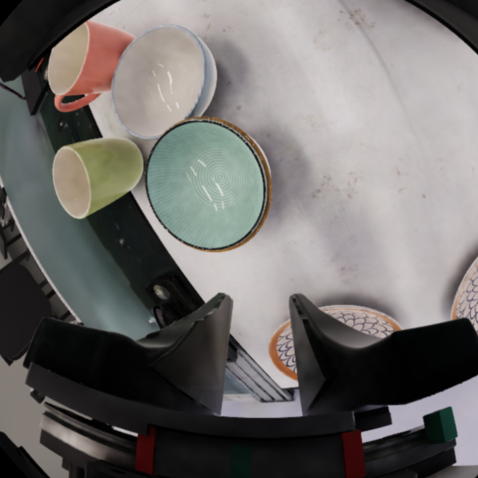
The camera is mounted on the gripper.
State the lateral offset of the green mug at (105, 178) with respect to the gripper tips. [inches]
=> left 6.3 inches
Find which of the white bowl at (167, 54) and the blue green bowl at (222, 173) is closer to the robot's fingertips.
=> the blue green bowl
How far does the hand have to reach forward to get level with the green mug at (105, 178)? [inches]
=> 4.2 inches
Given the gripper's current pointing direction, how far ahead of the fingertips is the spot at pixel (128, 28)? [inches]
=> 9.5 inches
